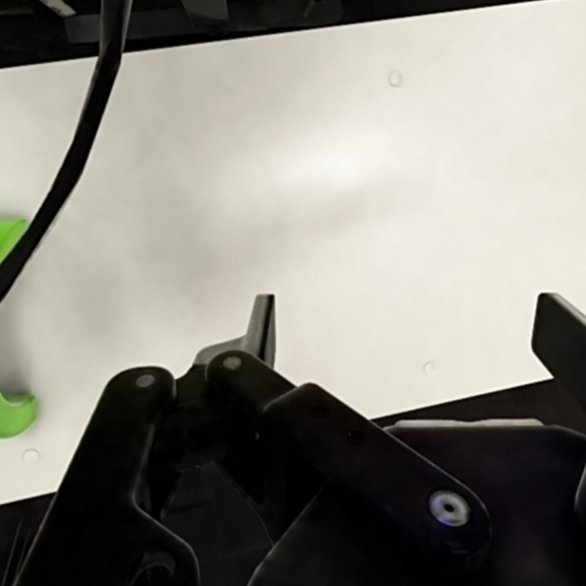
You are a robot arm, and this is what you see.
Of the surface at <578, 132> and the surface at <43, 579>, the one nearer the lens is the surface at <43, 579>.
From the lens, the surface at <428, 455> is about 9.0 centimetres away.
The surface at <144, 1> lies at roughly 94.2 centimetres from the camera.
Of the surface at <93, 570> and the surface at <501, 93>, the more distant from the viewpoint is the surface at <501, 93>.
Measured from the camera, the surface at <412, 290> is 36.0 centimetres away.
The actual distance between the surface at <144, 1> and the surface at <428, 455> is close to 113.7 centimetres.
